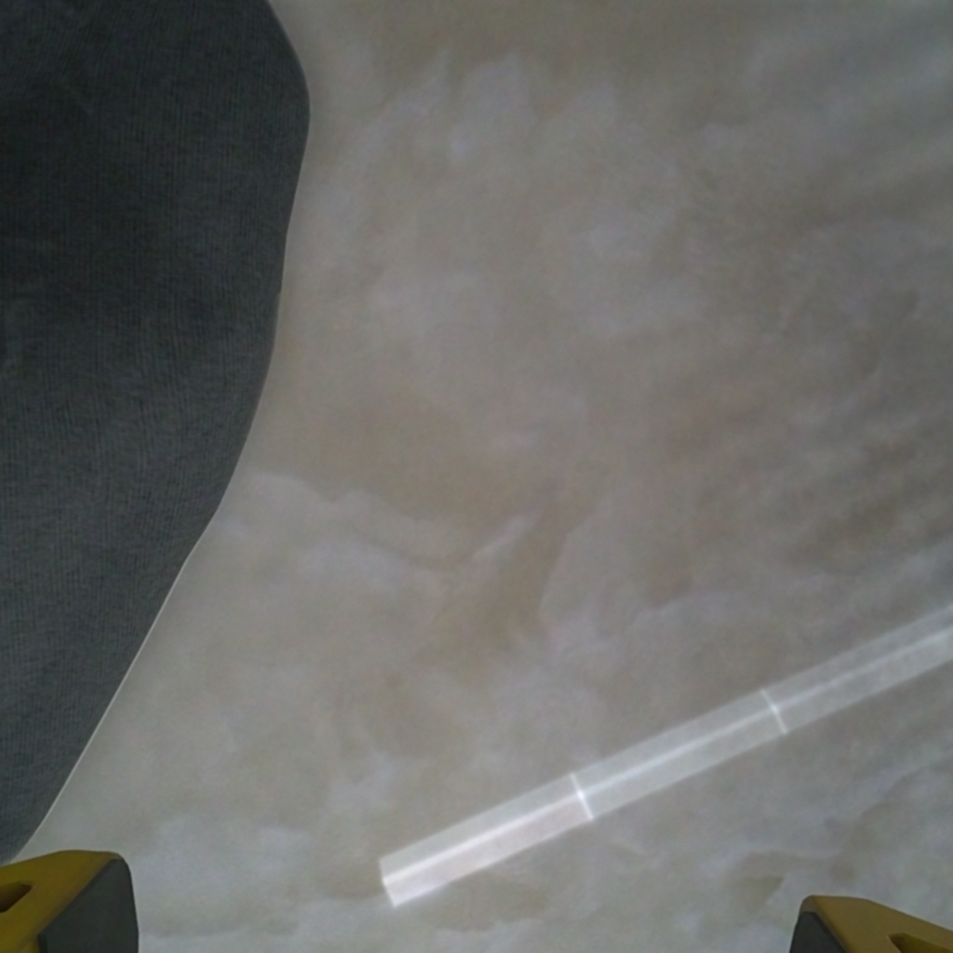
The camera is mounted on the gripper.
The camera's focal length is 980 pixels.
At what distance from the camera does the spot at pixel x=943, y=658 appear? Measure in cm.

22.5 cm.

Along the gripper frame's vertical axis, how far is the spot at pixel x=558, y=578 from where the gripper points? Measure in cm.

2.7 cm down.

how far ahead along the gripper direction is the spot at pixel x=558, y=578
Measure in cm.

11.7 cm.

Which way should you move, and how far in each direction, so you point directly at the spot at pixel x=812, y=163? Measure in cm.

6.4 cm right, 5.7 cm up.

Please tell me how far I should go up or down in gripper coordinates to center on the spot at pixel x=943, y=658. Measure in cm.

5.1 cm down.

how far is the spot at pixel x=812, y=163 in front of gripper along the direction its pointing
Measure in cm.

13.8 cm.

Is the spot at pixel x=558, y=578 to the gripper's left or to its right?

Right.

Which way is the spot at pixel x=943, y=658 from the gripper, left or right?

Right.

